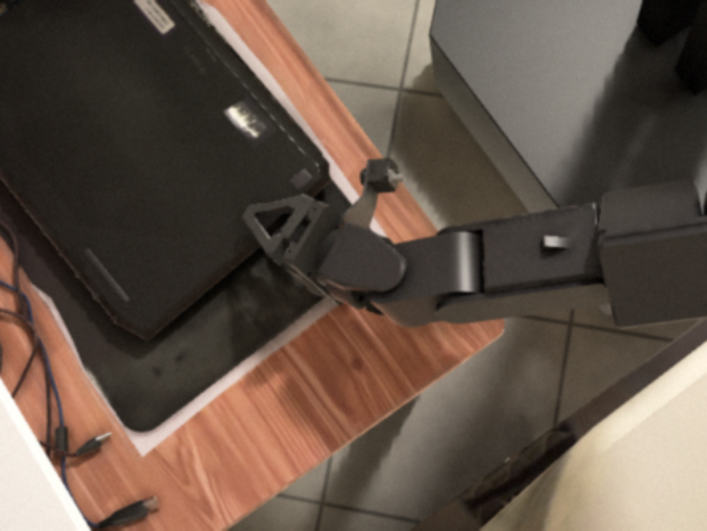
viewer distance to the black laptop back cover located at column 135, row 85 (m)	1.3
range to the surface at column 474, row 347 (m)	1.2
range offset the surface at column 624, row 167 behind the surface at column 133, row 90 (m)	0.6
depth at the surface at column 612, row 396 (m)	1.6
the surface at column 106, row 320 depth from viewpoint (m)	1.2
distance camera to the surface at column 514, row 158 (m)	1.9
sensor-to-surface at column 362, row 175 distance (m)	1.2
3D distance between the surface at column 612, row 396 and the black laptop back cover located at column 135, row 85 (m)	0.7
